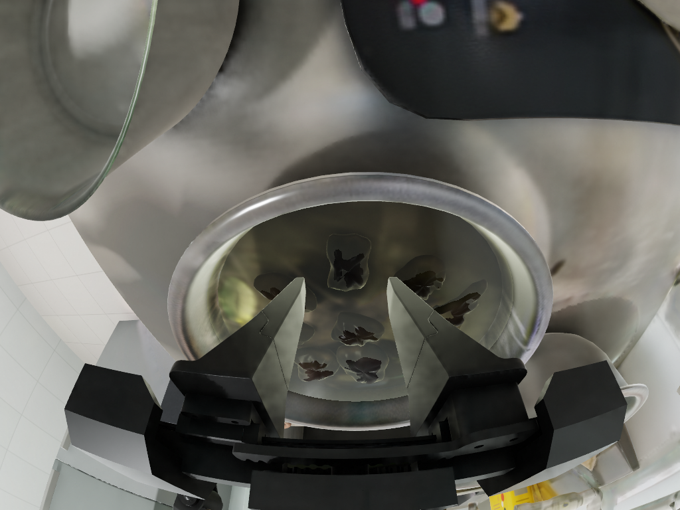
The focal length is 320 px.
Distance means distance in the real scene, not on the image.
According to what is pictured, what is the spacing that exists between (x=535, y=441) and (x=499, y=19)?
5.48 inches

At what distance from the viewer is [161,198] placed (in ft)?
0.594

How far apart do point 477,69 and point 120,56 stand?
0.587ft

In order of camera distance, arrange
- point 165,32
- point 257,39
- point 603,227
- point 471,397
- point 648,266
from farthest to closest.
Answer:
point 648,266 > point 603,227 > point 257,39 > point 471,397 > point 165,32

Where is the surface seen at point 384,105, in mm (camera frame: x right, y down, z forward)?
(22, -76, 147)

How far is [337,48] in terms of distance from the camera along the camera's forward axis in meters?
0.129

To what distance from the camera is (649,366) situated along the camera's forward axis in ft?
0.868

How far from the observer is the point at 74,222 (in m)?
0.191

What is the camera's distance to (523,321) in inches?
6.62

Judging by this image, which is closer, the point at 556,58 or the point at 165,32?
the point at 165,32

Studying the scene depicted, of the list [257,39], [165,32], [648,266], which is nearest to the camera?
[165,32]

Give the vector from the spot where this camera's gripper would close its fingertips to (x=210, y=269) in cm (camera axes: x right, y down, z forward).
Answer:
(-7.2, -0.6, 0.4)

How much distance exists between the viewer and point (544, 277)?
0.433 ft

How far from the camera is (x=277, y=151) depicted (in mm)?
163

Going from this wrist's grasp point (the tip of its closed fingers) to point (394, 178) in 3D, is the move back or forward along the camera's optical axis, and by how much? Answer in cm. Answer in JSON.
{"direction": "back", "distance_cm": 4.7}

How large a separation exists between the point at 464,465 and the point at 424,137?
5.94 inches

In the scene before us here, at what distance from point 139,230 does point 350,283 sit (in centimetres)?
15.8

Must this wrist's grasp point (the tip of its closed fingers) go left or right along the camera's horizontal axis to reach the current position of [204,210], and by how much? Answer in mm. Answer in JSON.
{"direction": "left", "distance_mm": 90}

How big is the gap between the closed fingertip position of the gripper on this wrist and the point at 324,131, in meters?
0.079

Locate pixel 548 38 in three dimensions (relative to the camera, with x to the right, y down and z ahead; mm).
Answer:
(79, -82, 81)

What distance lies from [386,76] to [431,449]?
120 mm

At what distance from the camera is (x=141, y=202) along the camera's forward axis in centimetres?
18.2

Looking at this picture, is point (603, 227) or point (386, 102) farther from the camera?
point (603, 227)

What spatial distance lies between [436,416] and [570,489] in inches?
25.80

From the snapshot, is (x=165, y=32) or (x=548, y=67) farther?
(x=548, y=67)

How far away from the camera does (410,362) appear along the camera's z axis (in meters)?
0.116

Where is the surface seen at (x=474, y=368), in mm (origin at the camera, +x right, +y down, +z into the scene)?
(39, 33, 82)
